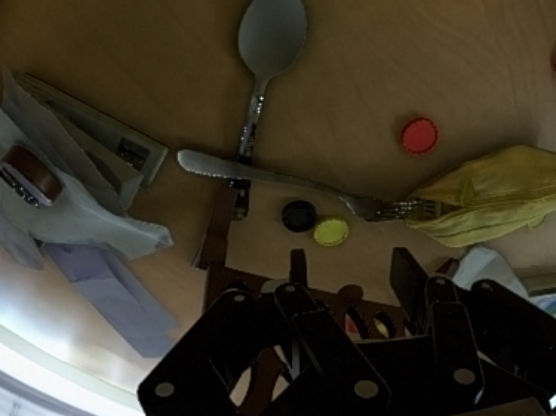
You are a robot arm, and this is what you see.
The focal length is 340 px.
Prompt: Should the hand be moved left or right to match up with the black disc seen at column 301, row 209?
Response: left

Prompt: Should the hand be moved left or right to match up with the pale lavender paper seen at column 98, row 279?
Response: left

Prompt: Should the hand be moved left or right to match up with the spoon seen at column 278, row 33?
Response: left

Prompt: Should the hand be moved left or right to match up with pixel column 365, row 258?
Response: right

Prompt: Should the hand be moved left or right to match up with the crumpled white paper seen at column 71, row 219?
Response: left

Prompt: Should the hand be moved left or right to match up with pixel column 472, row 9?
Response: right

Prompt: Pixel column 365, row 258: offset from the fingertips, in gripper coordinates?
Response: right: 1.9 inches / down: 2.8 inches / forward: 6.2 inches

